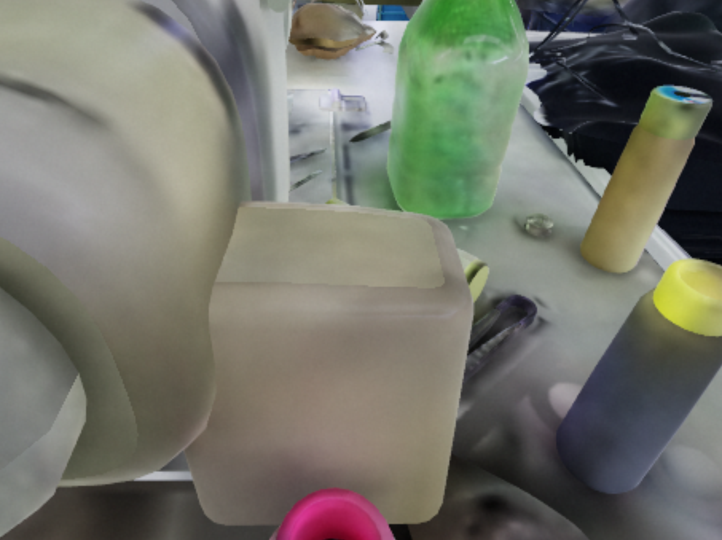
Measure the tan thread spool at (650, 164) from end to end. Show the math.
True size ≈ 12.5 cm
Edge pixels: (602, 269), (686, 87)
Size in pixels = √((686 − 602)² + (269 − 87)²) = 200 px
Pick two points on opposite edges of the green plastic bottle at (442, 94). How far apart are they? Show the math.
True size ≈ 9.1 cm
Edge pixels: (395, 89), (519, 103)
Size in pixels = √((519 − 395)² + (103 − 89)²) = 125 px
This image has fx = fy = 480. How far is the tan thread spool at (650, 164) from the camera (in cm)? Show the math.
Distance from the camera = focal length × true size / size in pixels = 480 × 12.5 / 200 = 30.0 cm
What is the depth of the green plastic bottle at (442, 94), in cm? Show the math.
Distance from the camera = focal length × true size / size in pixels = 480 × 9.1 / 125 = 34.9 cm
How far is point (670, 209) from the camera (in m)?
0.48
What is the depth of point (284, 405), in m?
0.11
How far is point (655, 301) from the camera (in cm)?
17.4
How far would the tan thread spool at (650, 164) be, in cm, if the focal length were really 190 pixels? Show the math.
Distance from the camera = focal length × true size / size in pixels = 190 × 12.5 / 200 = 11.9 cm
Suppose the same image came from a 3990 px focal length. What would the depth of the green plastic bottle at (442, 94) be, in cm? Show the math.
Distance from the camera = focal length × true size / size in pixels = 3990 × 9.1 / 125 = 290.5 cm
